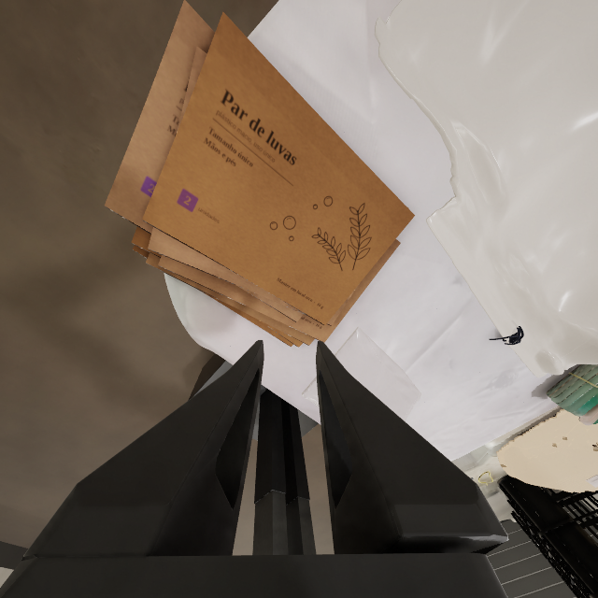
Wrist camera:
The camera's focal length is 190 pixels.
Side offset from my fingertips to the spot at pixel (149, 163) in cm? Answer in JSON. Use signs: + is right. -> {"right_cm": -9.5}
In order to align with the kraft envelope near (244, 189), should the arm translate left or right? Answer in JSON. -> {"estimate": "left"}
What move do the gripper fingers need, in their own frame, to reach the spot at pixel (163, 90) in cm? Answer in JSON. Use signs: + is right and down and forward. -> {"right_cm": -7.6, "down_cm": -13.0, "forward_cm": 8.5}
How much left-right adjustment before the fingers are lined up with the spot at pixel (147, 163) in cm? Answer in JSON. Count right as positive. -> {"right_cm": -9.6}
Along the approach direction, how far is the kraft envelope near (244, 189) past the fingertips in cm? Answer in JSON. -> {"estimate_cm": 8.0}
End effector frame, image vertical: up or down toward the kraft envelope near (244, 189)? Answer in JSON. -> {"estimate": "up"}
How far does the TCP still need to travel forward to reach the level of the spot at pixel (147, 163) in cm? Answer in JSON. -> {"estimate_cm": 7.8}
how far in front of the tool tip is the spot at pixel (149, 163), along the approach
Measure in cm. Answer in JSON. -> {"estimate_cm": 7.9}
